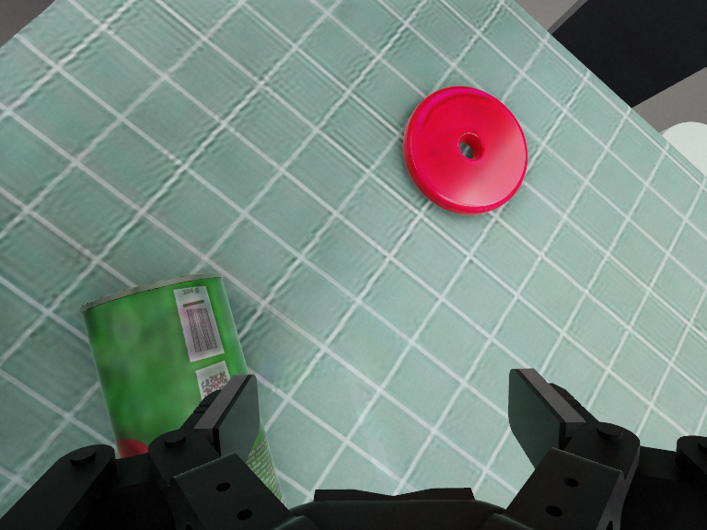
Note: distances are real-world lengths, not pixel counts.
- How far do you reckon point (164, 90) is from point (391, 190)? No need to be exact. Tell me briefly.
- Just about 6 inches.
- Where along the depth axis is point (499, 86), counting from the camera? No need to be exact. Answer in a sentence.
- Point (499, 86) sits about 13 inches away.
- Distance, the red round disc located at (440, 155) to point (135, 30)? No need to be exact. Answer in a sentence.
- They're about 9 inches apart.
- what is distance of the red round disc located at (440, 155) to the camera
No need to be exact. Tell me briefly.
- Around 12 inches.
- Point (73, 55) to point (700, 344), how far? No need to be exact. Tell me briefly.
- About 20 inches apart.
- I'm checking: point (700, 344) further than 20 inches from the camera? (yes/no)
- no
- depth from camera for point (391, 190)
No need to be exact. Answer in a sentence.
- The camera is 12 inches from point (391, 190).
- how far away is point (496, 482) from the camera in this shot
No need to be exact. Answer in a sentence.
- The camera is 12 inches from point (496, 482).
